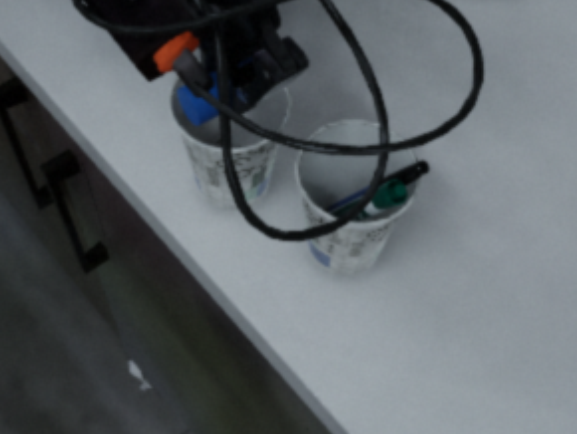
checking depth order, the spot at pixel 96,70 or the spot at pixel 188,367 nearer the camera?

spot at pixel 96,70

Which object lies further away from the lens, the spot at pixel 219,419 or the spot at pixel 172,186?

spot at pixel 219,419

What's the distance from my viewpoint to the spot at pixel 144,343? (in m) Number only.

1.242

How far into the scene is the spot at pixel 536,118, counting from the camera? (in m) Number only.

0.798

Find the depth of the spot at pixel 241,40. (in m) Number only.

0.550

